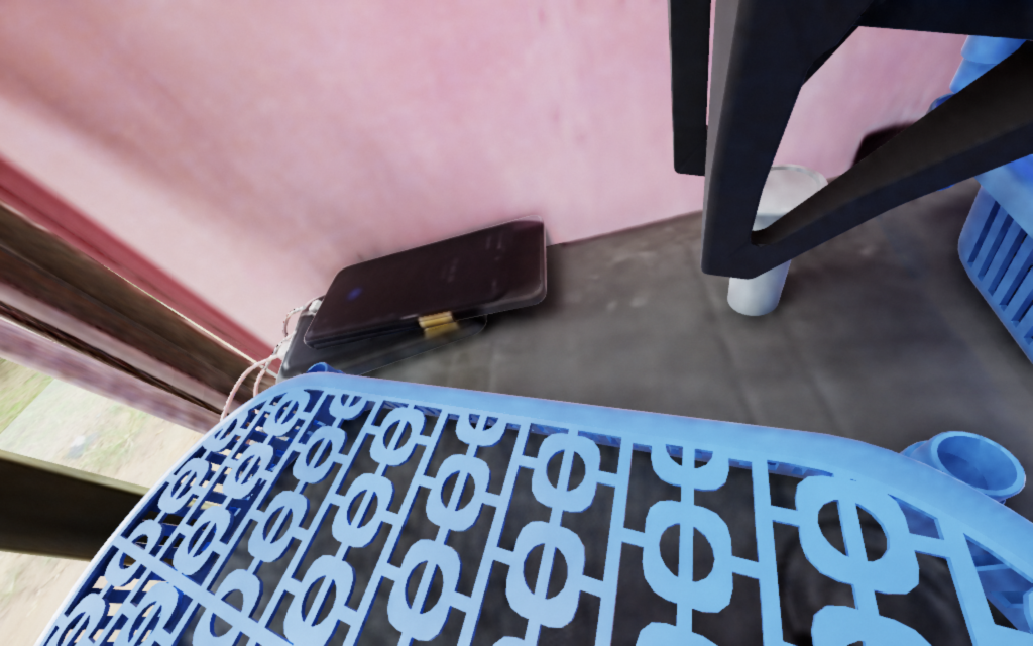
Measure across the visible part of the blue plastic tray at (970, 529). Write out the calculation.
True size ≈ 27.2 cm
Opposite edges: (137, 504), (1003, 504)
Size in the image = 1003 - 137 = 866 px
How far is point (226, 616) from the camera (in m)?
0.11
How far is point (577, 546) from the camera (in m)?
0.09
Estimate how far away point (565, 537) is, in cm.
9.6
